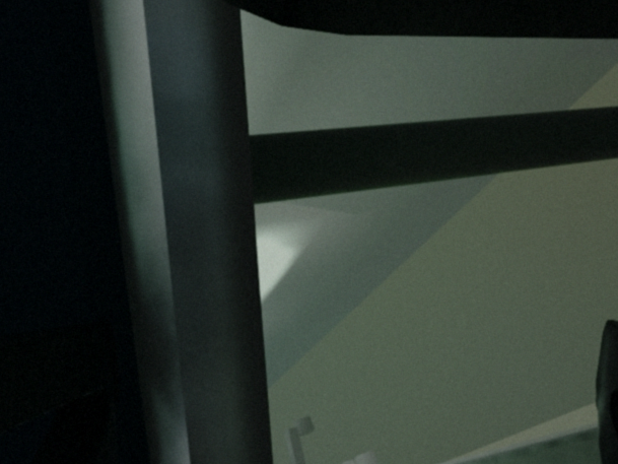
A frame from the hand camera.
closer one (pixel (20, 79), pixel (340, 164)): pixel (20, 79)
pixel (161, 22) camera depth: 95 millimeters
pixel (196, 309) depth value: 104 millimeters
measured depth of pixel (463, 167): 487 millimeters
range to pixel (518, 141): 503 millimeters
pixel (124, 334) distance from lens: 116 millimeters
dist pixel (340, 164) to pixel (161, 22): 347 millimeters
